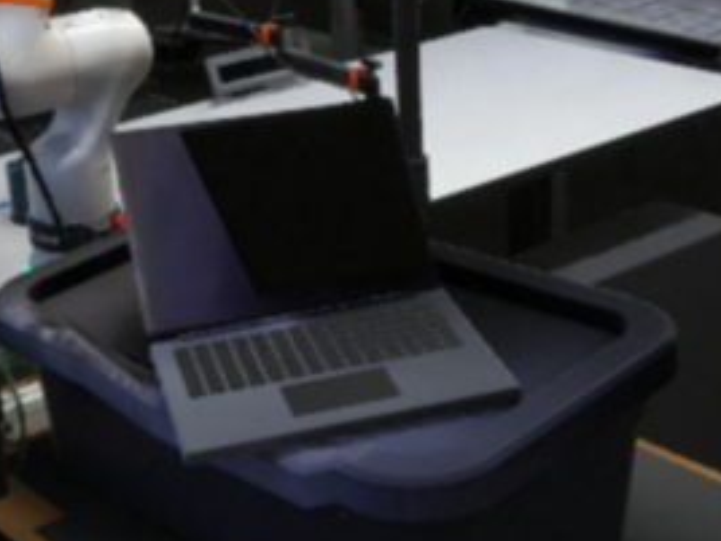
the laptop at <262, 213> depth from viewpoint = 1.61 m
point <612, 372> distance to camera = 1.42 m
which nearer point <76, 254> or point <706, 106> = Point <76, 254>
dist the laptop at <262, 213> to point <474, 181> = 1.05 m
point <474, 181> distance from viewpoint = 2.62 m
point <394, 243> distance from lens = 1.62 m
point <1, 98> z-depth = 1.83 m
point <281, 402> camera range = 1.43 m
